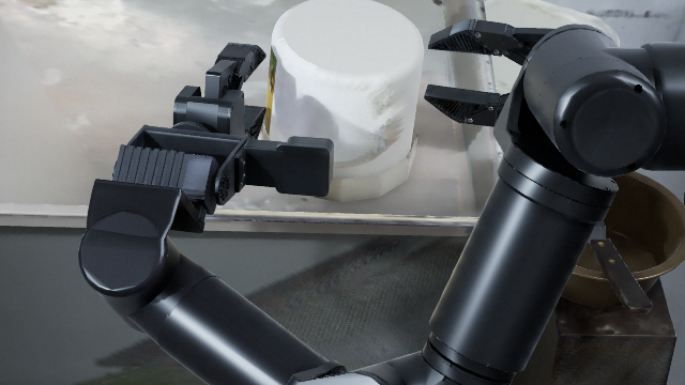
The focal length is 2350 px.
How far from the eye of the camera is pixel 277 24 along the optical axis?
2.253m

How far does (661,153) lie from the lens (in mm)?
1789

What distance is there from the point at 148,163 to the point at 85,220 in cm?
21.1

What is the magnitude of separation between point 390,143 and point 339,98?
0.084 meters

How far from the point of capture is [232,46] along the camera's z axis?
2.202m

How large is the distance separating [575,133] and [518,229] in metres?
0.097

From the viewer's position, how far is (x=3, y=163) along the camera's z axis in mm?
2272

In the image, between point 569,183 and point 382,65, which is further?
point 382,65

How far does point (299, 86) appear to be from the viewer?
2212 mm

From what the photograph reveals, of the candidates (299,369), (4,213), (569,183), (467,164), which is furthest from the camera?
(467,164)

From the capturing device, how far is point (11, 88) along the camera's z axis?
2.366 metres

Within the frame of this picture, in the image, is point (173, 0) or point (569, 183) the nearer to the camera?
point (569, 183)

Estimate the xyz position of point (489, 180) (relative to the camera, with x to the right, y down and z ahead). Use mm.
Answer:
(143, -12, 2286)

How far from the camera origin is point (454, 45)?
227.3 cm

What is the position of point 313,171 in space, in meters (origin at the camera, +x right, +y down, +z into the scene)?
(-0.026, -0.018, 2.054)

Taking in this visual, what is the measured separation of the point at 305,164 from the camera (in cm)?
205.3

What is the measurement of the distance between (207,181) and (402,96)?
11.69 inches
